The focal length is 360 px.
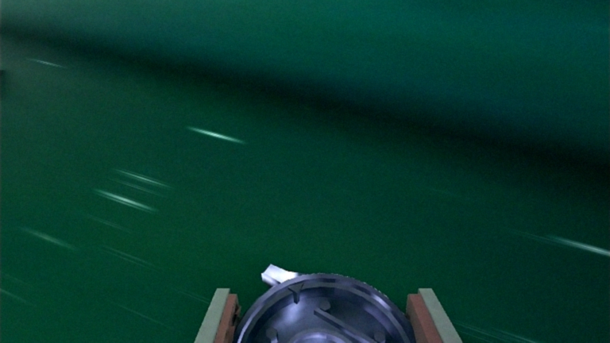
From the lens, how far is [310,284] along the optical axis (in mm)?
100

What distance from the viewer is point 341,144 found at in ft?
0.699

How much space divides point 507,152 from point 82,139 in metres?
0.257

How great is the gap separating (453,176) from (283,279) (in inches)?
5.25

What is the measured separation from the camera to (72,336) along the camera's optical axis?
0.503 feet

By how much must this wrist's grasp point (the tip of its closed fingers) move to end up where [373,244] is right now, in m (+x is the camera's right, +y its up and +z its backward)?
(0.028, 0.005, -0.077)

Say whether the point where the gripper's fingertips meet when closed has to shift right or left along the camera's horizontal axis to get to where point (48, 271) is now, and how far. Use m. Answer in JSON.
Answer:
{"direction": "left", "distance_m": 0.128}

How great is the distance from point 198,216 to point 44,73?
0.614 ft

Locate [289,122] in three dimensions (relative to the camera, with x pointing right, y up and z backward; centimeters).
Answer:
(-1.0, 3.1, -22.6)

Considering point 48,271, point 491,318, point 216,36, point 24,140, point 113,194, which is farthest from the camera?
point 216,36

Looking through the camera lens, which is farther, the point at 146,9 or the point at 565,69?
the point at 146,9

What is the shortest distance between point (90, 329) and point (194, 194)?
7.7 centimetres

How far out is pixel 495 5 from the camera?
0.986 feet

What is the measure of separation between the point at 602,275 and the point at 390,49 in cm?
18.9

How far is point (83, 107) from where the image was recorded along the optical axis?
242 millimetres

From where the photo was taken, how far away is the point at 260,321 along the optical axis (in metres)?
0.094

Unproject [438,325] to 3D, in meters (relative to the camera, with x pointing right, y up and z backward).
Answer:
(0.031, -0.035, -0.081)

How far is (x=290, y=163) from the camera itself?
8.12 inches

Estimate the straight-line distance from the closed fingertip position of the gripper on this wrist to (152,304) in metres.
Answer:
0.099

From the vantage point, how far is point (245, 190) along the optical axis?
0.196 meters

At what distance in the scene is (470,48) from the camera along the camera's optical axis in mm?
265

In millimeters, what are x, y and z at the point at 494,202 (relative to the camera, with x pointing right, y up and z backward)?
(98, -16, -185)

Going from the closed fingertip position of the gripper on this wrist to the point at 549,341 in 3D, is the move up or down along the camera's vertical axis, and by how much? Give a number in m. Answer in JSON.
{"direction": "down", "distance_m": 0.028}

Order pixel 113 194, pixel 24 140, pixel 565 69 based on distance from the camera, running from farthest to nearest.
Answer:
pixel 565 69
pixel 24 140
pixel 113 194

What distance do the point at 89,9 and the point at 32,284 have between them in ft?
0.853

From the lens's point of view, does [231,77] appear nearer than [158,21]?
Yes

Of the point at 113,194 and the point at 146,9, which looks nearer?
the point at 113,194
